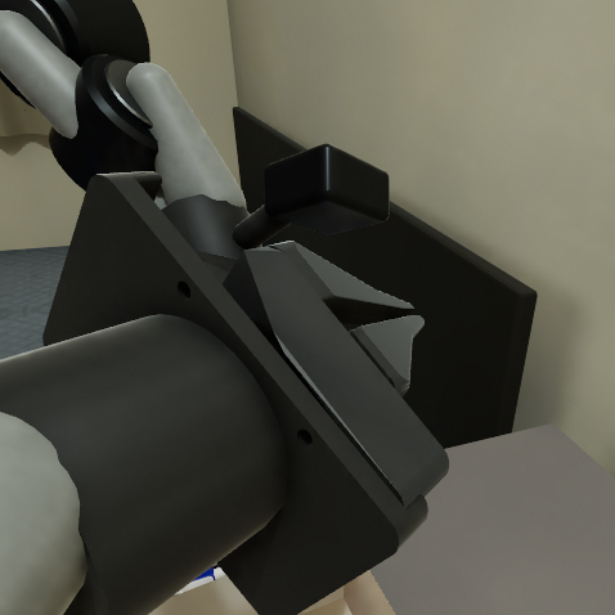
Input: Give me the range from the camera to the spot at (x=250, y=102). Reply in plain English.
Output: The distance from the camera to the spot at (x=250, y=102) is 2.011 m.
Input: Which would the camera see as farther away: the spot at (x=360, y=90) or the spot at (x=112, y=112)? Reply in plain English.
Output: Comparing the spot at (x=360, y=90) with the spot at (x=112, y=112), the object at greater depth is the spot at (x=360, y=90).
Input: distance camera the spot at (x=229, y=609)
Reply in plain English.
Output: The spot at (x=229, y=609) is at a depth of 0.362 m.
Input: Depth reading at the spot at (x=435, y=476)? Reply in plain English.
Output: Measured from the camera, the spot at (x=435, y=476) is 0.125 m away.
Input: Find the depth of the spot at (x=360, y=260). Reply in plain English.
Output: The camera sees the spot at (x=360, y=260) at a depth of 1.133 m.
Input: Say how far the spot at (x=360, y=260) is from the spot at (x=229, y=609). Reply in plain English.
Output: Taking depth into account, the spot at (x=360, y=260) and the spot at (x=229, y=609) are 0.835 m apart.
